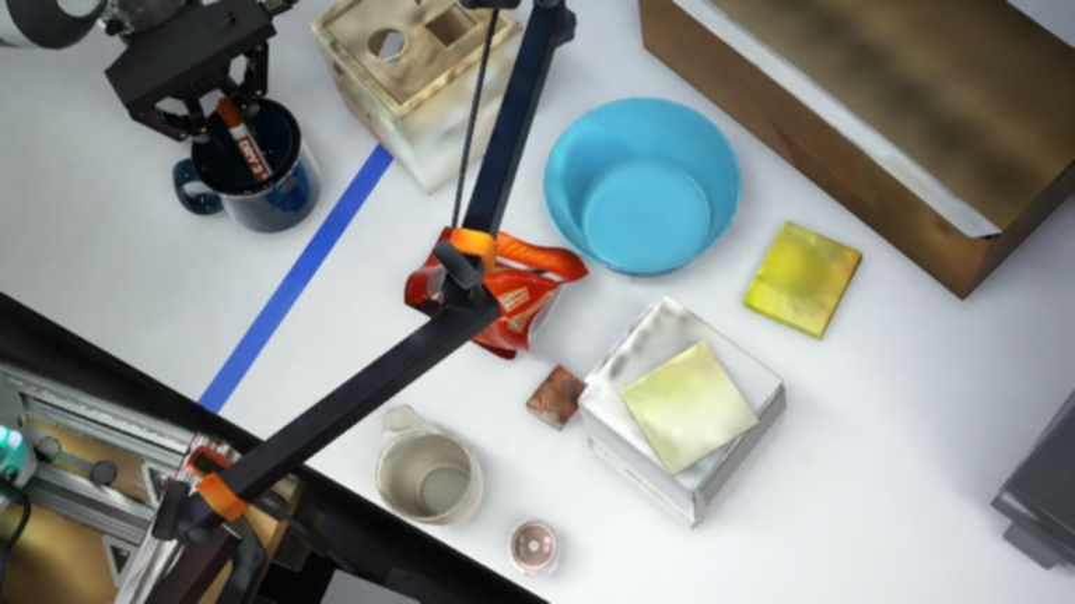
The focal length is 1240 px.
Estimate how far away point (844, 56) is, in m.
1.051
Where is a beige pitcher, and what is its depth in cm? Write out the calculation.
Pixel: (444, 491)
Edges: (380, 445), (476, 508)
Span in the image = sqrt((476 - 380)^2 + (508 - 445)^2) = 115 px
Actual span: about 9.9 cm
Depth = focal length * actual span / span in the image = 1240 * 9.9 / 115 = 106.7 cm
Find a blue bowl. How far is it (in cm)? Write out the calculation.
Pixel: (627, 171)
Edges: (555, 141), (727, 227)
Span in the image = sqrt((727 - 555)^2 + (227 - 141)^2) = 192 px
Actual span: about 17.7 cm
Depth = focal length * actual span / span in the image = 1240 * 17.7 / 192 = 114.3 cm
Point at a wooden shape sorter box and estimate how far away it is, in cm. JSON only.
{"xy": [422, 151], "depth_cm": 113.8}
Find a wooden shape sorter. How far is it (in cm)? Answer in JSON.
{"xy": [416, 60], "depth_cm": 110.3}
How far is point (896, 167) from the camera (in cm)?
102.1
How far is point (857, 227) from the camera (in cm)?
114.3
